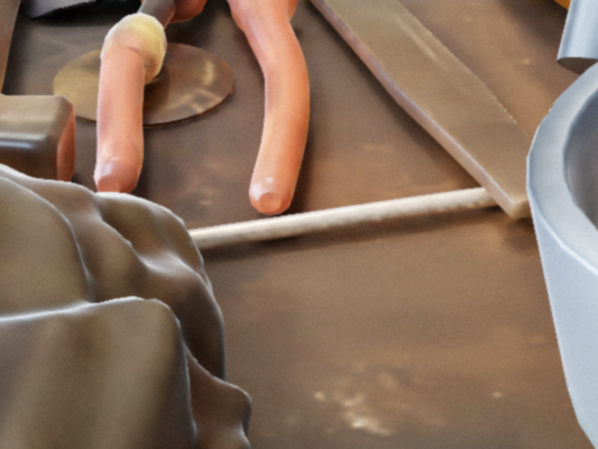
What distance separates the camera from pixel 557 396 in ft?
0.94

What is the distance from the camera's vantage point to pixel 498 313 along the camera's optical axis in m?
0.31

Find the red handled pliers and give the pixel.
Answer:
(285,136)

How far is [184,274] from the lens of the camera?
0.838ft

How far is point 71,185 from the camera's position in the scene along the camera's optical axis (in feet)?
0.85

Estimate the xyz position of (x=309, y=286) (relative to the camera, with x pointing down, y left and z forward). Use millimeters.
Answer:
(15, -2, 321)

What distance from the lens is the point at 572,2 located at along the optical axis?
142 millimetres

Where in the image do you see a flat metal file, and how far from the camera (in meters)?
(439, 75), 0.391 meters

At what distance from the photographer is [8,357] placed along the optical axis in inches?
8.21

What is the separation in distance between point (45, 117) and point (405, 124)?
0.10 m

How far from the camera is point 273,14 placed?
0.41 m

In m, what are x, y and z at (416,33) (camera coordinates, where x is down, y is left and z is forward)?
(-0.058, -0.036, 0.417)

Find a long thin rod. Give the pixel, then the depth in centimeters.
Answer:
(479, 200), 34.4 centimeters

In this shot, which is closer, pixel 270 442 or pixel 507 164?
pixel 270 442

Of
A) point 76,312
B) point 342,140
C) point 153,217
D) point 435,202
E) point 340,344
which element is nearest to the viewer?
point 76,312

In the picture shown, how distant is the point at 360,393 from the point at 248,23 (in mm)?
164

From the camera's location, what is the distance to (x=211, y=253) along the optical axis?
333 millimetres

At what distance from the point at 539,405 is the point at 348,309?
0.05 m

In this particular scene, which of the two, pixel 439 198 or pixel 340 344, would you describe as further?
pixel 439 198

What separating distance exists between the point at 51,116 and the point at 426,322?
0.11 m
